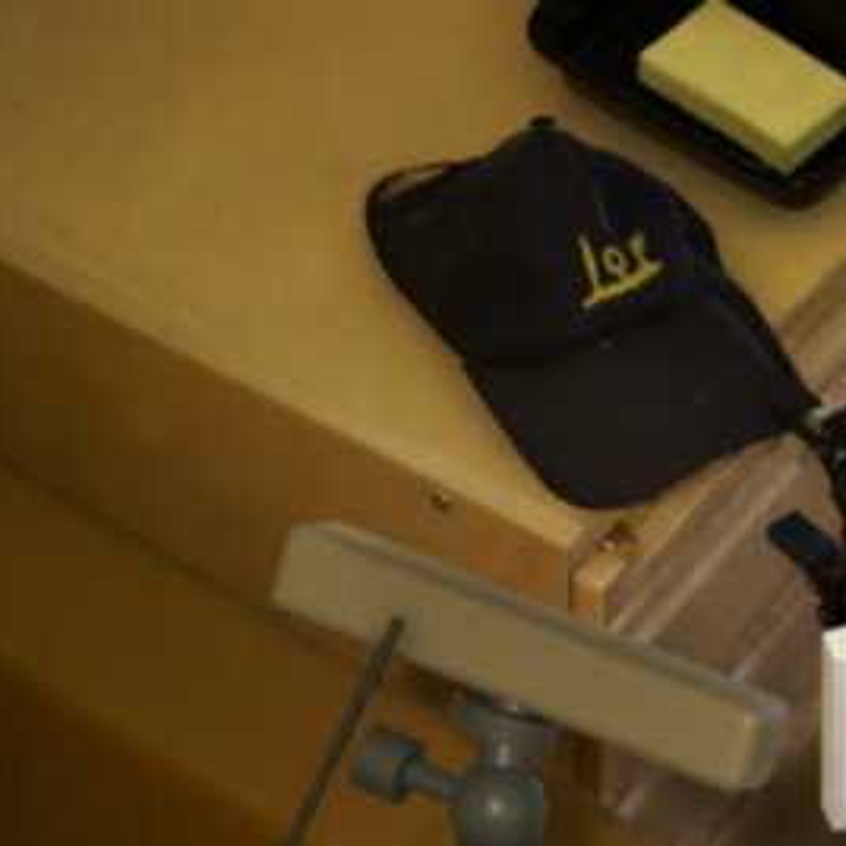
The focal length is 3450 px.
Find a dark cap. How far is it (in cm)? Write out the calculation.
Location: (651, 355)
Endpoints: (479, 158), (706, 464)
Apparent size = sqrt((706 - 479)**2 + (464 - 158)**2) = 381 px
Actual size ~ 21.3 cm
Depth = focal length * actual size / apparent size = 3450 * 21.3 / 381 = 192.9 cm
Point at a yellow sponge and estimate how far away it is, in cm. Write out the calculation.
Location: (692, 61)
Endpoints: (667, 31), (832, 138)
Apparent size = sqrt((832 - 667)**2 + (138 - 31)**2) = 197 px
Actual size ~ 11.8 cm
Depth = focal length * actual size / apparent size = 3450 * 11.8 / 197 = 206.6 cm
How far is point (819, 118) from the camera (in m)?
1.977
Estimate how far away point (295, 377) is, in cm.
185.6
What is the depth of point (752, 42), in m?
2.011
